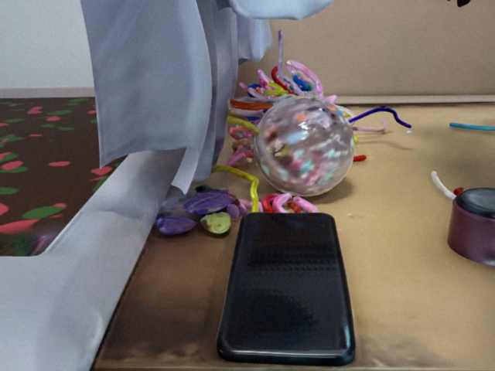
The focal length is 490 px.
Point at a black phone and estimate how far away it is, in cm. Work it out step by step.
Location: (298, 293)
Edge pixels: (226, 288), (348, 290)
Span in the image = sqrt((348 - 226)^2 + (290 - 288)^2) = 122 px
Actual span ≈ 8.1 cm
Depth = focal length * actual span / span in the image = 490 * 8.1 / 122 = 32.5 cm
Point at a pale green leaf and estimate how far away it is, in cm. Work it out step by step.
Location: (219, 222)
Edge pixels: (203, 226), (230, 221)
Span in the image = sqrt((230 - 203)^2 + (226 - 221)^2) = 27 px
Actual span ≈ 2.4 cm
Depth = focal length * actual span / span in the image = 490 * 2.4 / 27 = 43.6 cm
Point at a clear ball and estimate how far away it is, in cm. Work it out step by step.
Location: (293, 157)
Edge pixels: (253, 145), (355, 145)
Span in the image = 355 - 253 = 102 px
Actual span ≈ 10.1 cm
Depth = focal length * actual span / span in the image = 490 * 10.1 / 102 = 48.5 cm
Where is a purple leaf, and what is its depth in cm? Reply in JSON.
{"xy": [209, 199], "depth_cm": 46.0}
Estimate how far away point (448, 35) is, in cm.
101.3
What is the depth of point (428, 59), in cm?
102.7
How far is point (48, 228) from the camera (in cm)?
41.6
